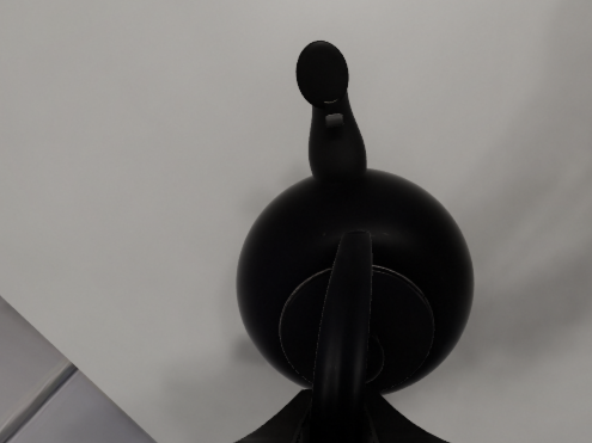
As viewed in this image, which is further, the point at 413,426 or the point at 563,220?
the point at 563,220

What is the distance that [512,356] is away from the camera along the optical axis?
10.73 inches

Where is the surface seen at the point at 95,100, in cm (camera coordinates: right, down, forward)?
(-12.9, -7.9, 23.9)

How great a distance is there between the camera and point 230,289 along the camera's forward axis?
0.906 feet

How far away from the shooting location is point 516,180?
22.4 centimetres

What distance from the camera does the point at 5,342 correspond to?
0.303m

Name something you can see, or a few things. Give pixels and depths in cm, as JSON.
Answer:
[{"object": "black teapot", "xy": [343, 211], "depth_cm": 14.5}]

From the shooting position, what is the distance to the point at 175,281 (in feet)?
0.913

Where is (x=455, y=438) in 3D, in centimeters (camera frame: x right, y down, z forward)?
(16.2, 22.1, 30.9)

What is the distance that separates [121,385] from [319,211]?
11.06 inches

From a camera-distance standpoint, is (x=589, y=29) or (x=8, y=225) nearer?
(x=589, y=29)

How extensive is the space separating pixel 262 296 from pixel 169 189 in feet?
0.444

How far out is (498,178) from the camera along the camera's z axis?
22.5cm

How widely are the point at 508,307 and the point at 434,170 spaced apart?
0.462ft

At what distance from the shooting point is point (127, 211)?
26.3cm

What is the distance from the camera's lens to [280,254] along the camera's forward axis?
0.495 ft

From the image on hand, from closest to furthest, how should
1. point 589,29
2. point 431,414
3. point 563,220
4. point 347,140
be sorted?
point 347,140
point 589,29
point 563,220
point 431,414

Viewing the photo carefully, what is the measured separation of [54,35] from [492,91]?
282mm
